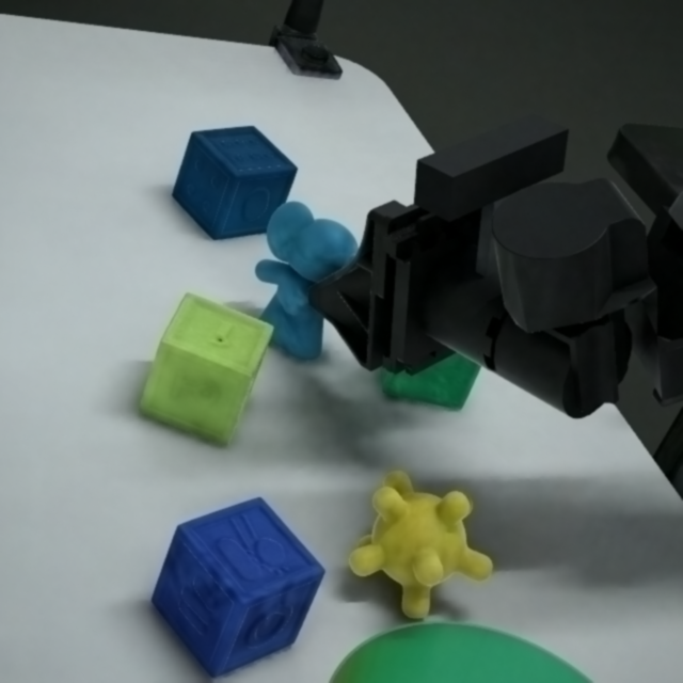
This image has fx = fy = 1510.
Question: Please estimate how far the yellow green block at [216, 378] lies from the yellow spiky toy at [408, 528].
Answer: 139 millimetres

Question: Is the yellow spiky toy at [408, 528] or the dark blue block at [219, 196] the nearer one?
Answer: the yellow spiky toy

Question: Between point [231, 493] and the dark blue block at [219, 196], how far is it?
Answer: 255 millimetres

